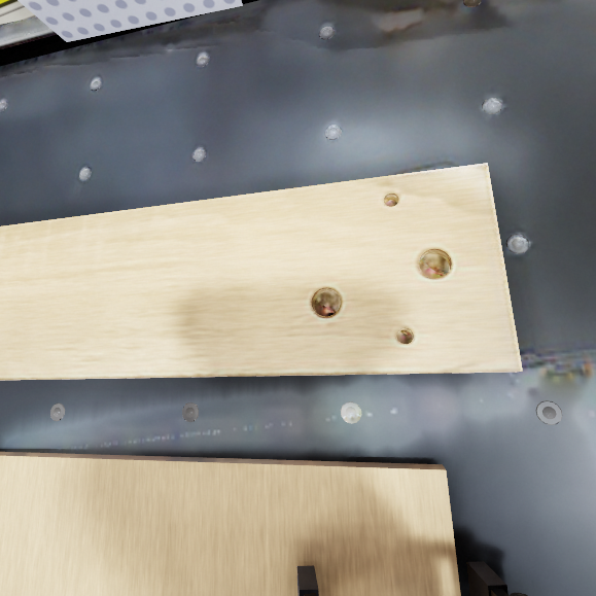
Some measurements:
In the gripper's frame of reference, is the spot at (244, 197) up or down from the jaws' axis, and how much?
Up by 16.9 cm.
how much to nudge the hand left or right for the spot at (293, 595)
Left by 3.9 cm.
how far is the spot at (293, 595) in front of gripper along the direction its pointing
1.0 cm.
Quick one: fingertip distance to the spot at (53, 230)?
24.1 cm.
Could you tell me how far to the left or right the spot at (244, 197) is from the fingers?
Left by 6.2 cm.
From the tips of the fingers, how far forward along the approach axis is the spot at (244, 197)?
1.6 cm.
